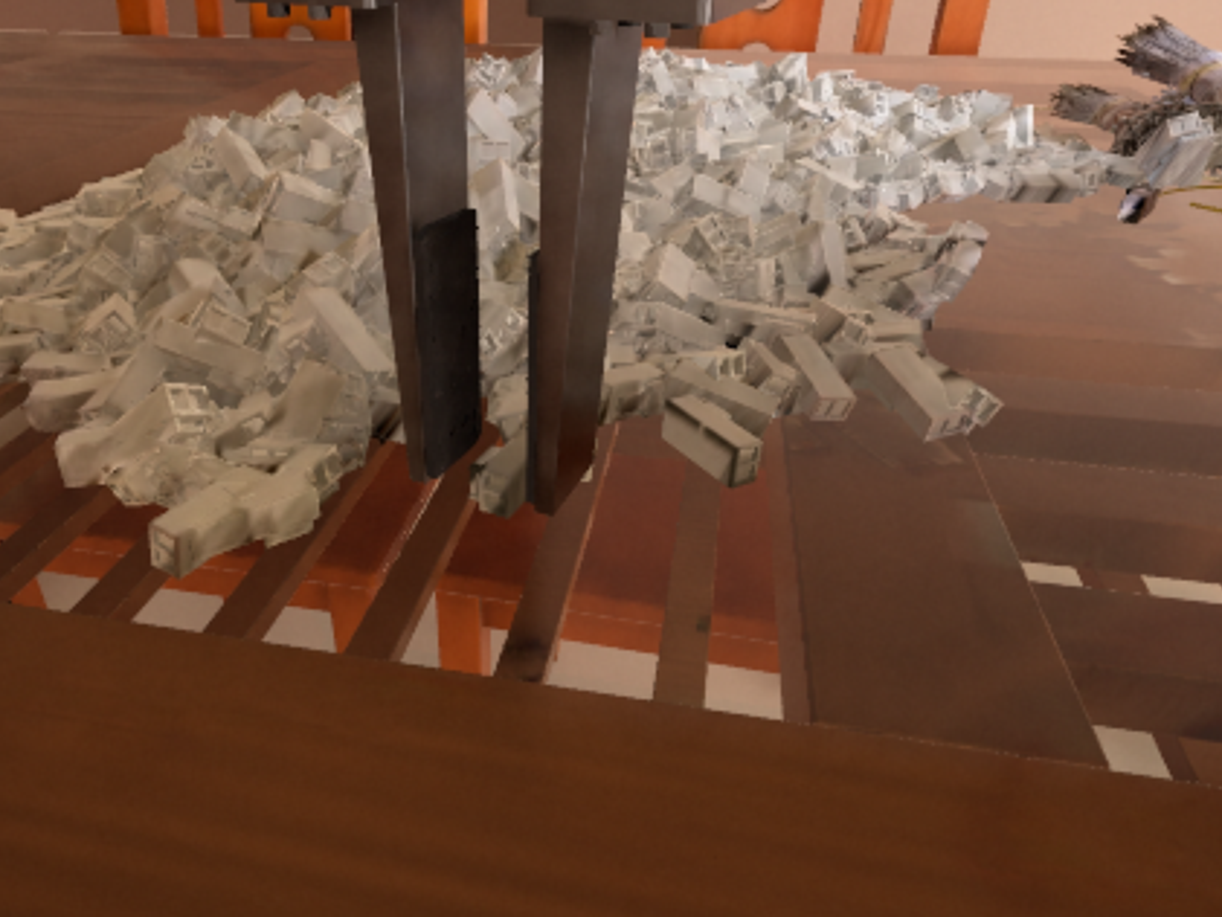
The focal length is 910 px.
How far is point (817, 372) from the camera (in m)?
0.241
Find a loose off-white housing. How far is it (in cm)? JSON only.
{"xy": [706, 439], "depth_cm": 21.7}
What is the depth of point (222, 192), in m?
0.300
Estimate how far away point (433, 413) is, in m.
0.185
